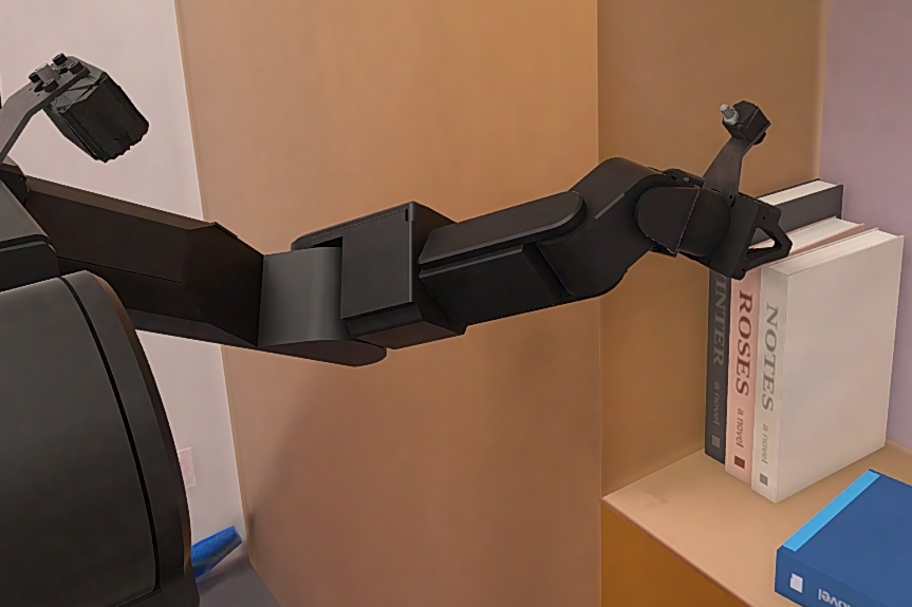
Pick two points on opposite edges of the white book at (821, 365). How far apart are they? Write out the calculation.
Physical size ≈ 24.1 cm
Edge pixels: (811, 484), (833, 241)
Apparent size = √((833 - 811)² + (484 - 241)²) = 244 px
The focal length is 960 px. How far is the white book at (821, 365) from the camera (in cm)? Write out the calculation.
Depth = focal length × physical size / apparent size = 960 × 24.1 / 244 = 94.8 cm
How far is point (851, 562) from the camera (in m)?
0.772
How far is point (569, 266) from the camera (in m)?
0.735
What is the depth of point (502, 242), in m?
0.745
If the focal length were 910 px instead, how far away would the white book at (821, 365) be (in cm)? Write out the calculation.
Depth = focal length × physical size / apparent size = 910 × 24.1 / 244 = 89.9 cm
